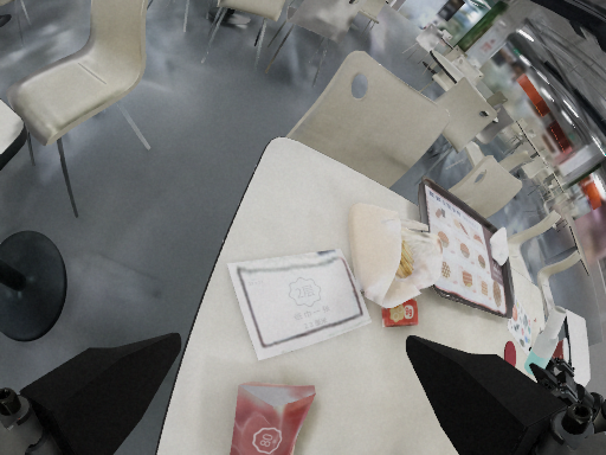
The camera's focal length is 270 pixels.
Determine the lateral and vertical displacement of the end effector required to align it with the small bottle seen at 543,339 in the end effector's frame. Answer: 32.5 cm to the right, 11.8 cm down.
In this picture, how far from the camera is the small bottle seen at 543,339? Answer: 23.1 cm.
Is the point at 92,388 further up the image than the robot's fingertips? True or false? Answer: False.
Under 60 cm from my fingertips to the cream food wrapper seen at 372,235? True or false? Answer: True.
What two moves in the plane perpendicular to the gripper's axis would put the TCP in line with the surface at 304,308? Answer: 0.6 cm to the right, 7.8 cm down.
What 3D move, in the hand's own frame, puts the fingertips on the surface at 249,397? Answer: 4.9 cm to the left, 13.6 cm down, 12.9 cm forward.
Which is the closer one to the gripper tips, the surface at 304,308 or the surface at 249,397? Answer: The surface at 249,397.
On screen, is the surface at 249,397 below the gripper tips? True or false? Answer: True.
